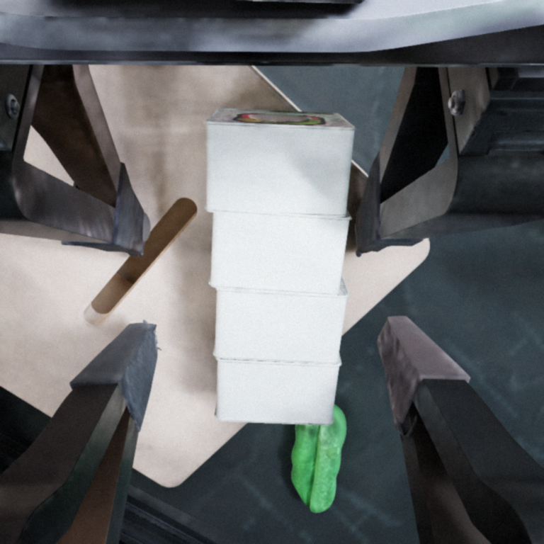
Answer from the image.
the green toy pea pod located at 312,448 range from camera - 31.4 cm.
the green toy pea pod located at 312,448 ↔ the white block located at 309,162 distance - 23.7 cm.
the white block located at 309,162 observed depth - 12.2 cm.
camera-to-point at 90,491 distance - 12.3 cm.
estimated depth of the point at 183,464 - 20.6 cm.
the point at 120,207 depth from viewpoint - 13.5 cm.
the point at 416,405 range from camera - 12.5 cm.
